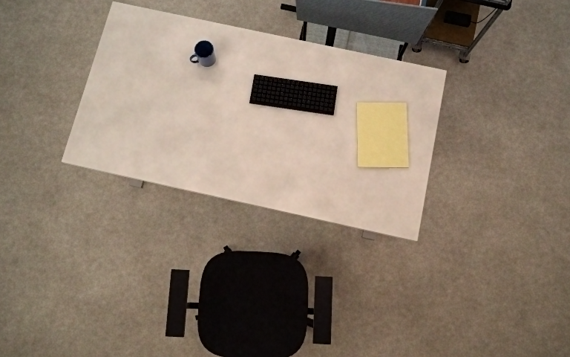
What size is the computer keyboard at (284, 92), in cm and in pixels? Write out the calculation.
Real span ≈ 35.8 cm
Edges: (251, 88), (335, 100)
Span in pixels = √((335 − 251)² + (100 − 88)²) = 85 px
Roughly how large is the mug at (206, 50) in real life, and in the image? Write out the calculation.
Real span ≈ 10.6 cm
Edges: (200, 64), (210, 42)
Span in pixels = √((210 − 200)² + (64 − 42)²) = 24 px
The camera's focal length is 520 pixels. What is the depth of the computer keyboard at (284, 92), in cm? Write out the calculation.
Distance = focal length × real span ÷ span in pixels = 520 × 35.8 ÷ 85 = 219.0 cm
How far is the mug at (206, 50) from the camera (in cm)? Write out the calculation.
Distance = focal length × real span ÷ span in pixels = 520 × 10.6 ÷ 24 = 229.7 cm
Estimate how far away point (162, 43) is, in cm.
224.7
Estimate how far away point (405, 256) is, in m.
2.773
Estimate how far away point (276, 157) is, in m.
2.143
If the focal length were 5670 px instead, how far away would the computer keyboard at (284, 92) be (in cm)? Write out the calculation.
Distance = focal length × real span ÷ span in pixels = 5670 × 35.8 ÷ 85 = 2388.1 cm
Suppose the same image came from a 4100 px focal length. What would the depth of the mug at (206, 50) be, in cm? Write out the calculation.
Distance = focal length × real span ÷ span in pixels = 4100 × 10.6 ÷ 24 = 1810.8 cm
